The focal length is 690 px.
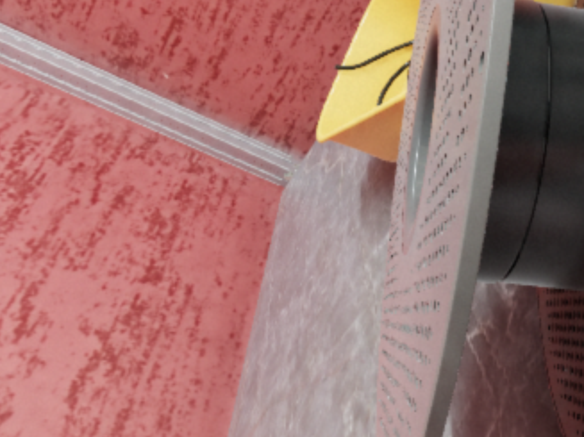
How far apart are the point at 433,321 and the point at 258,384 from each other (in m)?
0.542

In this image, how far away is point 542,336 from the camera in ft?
0.860

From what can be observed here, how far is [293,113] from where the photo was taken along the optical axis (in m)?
0.940

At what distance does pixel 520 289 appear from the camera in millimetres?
297

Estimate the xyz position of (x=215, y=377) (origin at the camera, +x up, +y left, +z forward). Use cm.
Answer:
(-15.5, 7.0, 73.2)

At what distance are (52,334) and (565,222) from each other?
0.606m

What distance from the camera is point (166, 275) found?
0.790 m

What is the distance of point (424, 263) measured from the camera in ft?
0.470

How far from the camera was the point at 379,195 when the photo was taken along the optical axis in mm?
542

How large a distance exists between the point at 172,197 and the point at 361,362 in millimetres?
490

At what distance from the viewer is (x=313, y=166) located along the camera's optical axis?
82.1cm

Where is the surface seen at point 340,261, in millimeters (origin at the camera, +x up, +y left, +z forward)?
(-34, -41, 567)

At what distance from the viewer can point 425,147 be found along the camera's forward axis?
220 millimetres

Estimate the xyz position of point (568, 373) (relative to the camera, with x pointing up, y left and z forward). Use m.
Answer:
(-0.053, -0.095, 0.227)

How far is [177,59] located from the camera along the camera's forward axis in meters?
0.911
